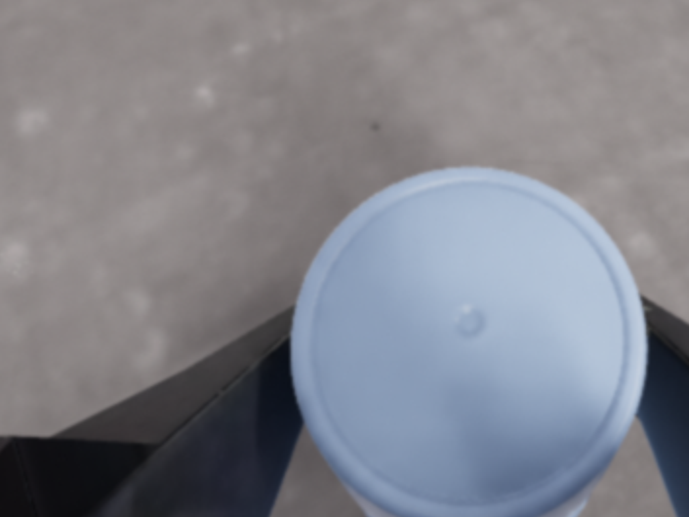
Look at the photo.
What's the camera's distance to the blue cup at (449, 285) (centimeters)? 10 centimeters
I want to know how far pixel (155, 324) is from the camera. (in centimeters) 26 centimeters
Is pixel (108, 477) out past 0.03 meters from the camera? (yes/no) Yes
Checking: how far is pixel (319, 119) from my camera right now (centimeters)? 28 centimeters
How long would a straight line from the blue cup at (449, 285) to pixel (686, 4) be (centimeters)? 28 centimeters
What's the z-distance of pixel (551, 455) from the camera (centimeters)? 9 centimeters
